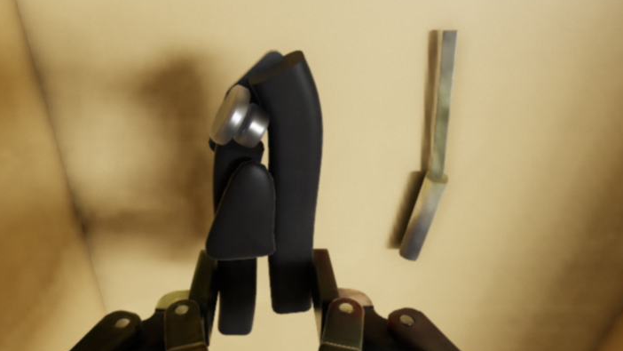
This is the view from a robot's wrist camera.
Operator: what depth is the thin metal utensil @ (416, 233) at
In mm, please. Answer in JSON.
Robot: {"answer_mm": 233}
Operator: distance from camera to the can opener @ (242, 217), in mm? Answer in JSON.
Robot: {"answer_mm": 140}
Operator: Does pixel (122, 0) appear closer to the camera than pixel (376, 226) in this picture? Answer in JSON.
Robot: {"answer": true}
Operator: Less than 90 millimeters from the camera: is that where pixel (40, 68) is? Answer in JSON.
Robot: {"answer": false}
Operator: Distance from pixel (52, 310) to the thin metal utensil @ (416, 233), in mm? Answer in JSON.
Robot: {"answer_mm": 199}
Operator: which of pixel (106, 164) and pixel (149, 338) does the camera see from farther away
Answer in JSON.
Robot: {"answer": "pixel (106, 164)"}
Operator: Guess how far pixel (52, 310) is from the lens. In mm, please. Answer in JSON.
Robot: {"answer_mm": 199}
